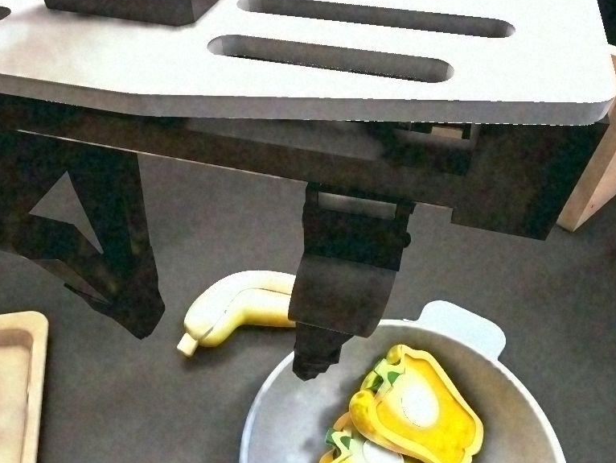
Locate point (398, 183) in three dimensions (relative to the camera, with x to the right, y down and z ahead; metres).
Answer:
(0.015, -0.008, 0.079)

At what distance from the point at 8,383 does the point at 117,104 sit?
25.6cm

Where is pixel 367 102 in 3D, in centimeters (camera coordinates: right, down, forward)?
(0.8, -1.6, 6.3)

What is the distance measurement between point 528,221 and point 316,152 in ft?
0.117

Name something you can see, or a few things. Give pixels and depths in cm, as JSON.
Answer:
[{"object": "yellow vegetable", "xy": [415, 418], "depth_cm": 20.7}, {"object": "banana", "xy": [244, 302], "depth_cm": 26.4}]

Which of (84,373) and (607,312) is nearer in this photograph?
(84,373)

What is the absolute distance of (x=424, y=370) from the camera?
0.727 ft

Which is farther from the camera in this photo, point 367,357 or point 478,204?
point 367,357

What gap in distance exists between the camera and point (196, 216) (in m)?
0.352

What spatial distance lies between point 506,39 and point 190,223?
0.978 feet

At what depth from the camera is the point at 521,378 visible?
0.854 ft

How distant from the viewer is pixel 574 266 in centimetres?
31.7

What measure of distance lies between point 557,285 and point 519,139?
0.274 meters

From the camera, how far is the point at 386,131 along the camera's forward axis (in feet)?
0.272

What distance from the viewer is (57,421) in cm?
24.3

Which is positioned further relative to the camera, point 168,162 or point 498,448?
point 168,162

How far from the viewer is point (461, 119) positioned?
6.4 cm

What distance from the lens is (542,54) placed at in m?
0.070
